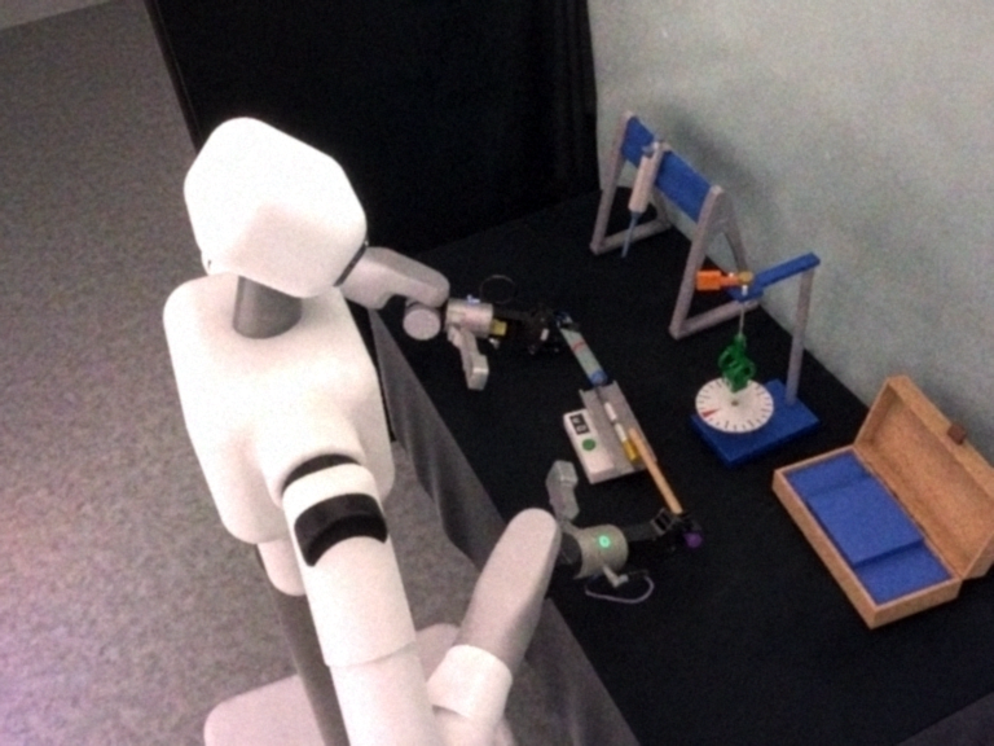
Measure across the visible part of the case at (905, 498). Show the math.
True size: about 24.5 cm
Edges: (821, 558), (975, 449)
Apparent size = sqrt((975 - 821)^2 + (558 - 449)^2) = 189 px
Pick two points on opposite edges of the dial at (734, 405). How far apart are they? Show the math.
True size: about 11.2 cm
Edges: (696, 402), (772, 409)
Apparent size = sqrt((772 - 696)^2 + (409 - 402)^2) = 76 px
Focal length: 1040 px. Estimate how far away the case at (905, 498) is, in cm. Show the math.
Distance = focal length * true size / apparent size = 1040 * 24.5 / 189 = 134.8 cm
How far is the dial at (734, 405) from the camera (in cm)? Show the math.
Distance = focal length * true size / apparent size = 1040 * 11.2 / 76 = 153.3 cm
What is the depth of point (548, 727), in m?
2.08
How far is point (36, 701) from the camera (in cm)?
224.0
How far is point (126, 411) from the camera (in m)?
2.87
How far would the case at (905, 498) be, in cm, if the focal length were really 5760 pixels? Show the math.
Distance = focal length * true size / apparent size = 5760 * 24.5 / 189 = 746.7 cm
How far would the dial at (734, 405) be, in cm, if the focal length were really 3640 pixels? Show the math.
Distance = focal length * true size / apparent size = 3640 * 11.2 / 76 = 536.4 cm
